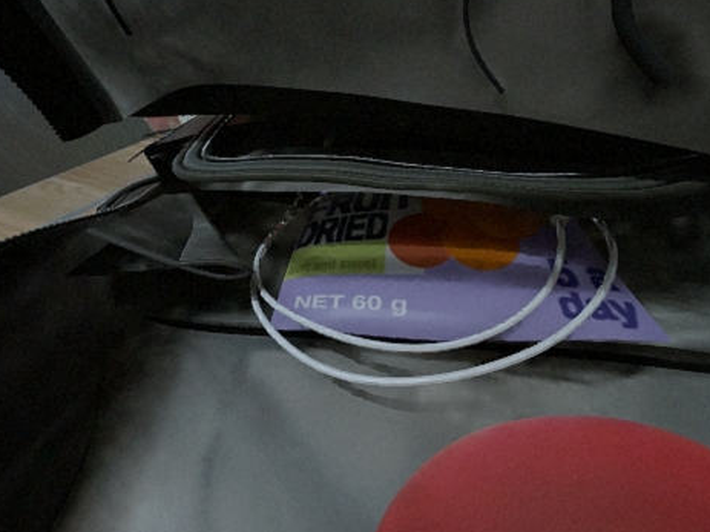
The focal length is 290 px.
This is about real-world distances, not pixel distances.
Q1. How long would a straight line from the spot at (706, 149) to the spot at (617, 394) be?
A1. approximately 8.4 centimeters

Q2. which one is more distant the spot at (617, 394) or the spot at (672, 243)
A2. the spot at (672, 243)

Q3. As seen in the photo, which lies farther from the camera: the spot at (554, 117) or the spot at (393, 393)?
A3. the spot at (393, 393)

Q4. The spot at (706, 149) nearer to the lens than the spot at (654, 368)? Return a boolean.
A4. true

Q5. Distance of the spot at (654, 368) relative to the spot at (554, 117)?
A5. approximately 10.4 centimeters

